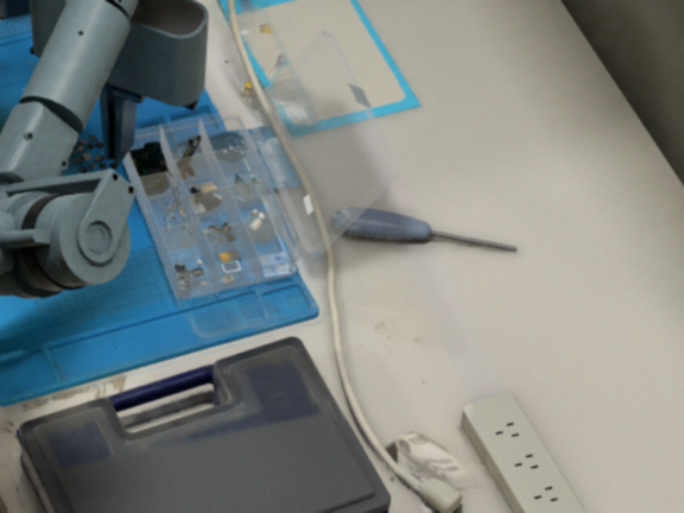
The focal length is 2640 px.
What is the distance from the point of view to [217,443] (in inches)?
84.93

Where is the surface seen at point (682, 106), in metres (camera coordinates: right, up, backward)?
(0.317, 0.140, -2.466)

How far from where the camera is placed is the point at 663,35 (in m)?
2.46

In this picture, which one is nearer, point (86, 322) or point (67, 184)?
point (67, 184)

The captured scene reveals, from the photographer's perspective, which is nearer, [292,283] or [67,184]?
[67,184]

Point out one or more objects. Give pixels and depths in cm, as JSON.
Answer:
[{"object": "clear compartment box", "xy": [169, 244], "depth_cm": 234.5}, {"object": "white power strip", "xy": [519, 468], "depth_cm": 219.5}, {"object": "white cable", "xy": [429, 491], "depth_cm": 218.5}, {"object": "clear box lid", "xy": [328, 145], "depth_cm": 236.2}]

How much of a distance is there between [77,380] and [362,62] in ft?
1.57

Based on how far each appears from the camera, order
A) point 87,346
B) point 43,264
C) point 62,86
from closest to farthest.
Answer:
point 43,264 → point 62,86 → point 87,346

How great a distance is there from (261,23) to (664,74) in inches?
15.57

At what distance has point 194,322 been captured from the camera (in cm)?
231.7

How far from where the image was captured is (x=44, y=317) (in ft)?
7.59

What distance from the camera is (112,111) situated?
2.30m

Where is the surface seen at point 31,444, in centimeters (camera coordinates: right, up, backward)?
(-25.4, -15.4, -215.3)

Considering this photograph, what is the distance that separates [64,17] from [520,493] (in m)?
0.55

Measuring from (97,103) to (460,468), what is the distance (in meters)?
0.53

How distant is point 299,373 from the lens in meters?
2.21

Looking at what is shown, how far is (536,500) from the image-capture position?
7.131 ft

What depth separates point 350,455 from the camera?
215.5 cm
